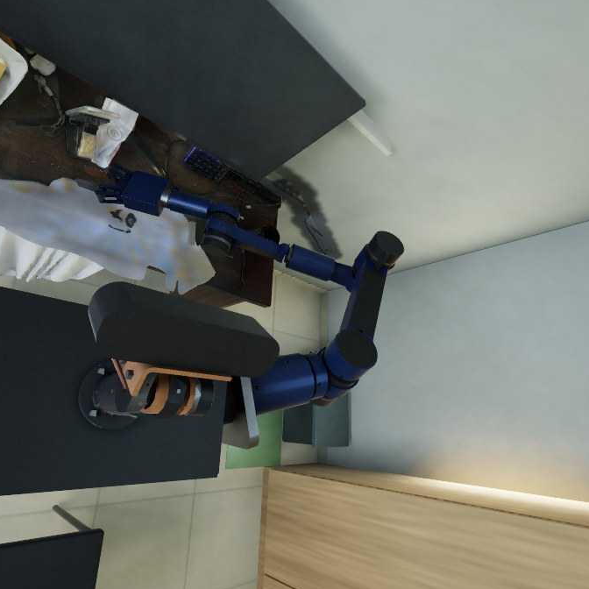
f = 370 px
**farther from camera: the black phone stand @ column 78, row 126 than the spot at pixel column 524, row 562? Write 1 for yes and 0 for no.**
0

**What is the depth separation between the spot at pixel column 36, row 472 and the spot at pixel column 138, row 475, the farther of the two (meters)? Use a full sentence.**
The depth of the spot at pixel column 138, row 475 minus the depth of the spot at pixel column 36, row 472 comes out to 0.062 m.

**depth of the spot at pixel column 234, row 74
Use meters. Use a full sentence.**
By my estimate, the spot at pixel column 234, row 74 is 0.845 m from the camera.

